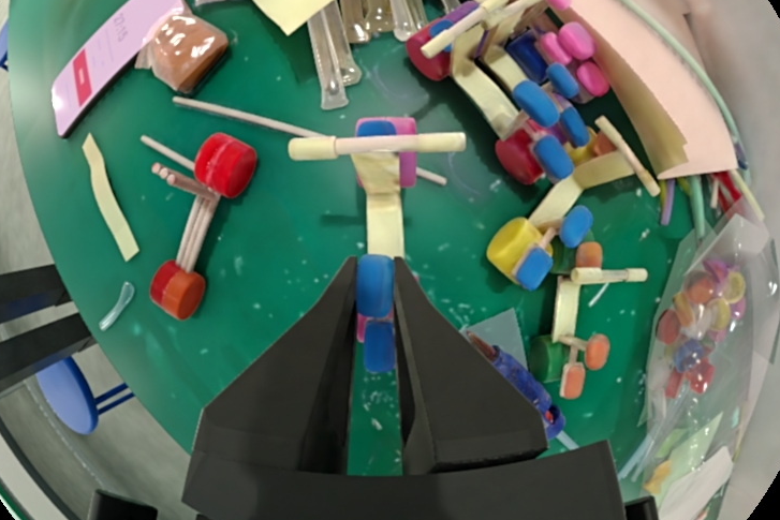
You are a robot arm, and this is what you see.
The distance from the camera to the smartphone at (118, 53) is 15.9 cm.
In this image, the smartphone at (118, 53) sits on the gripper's left.
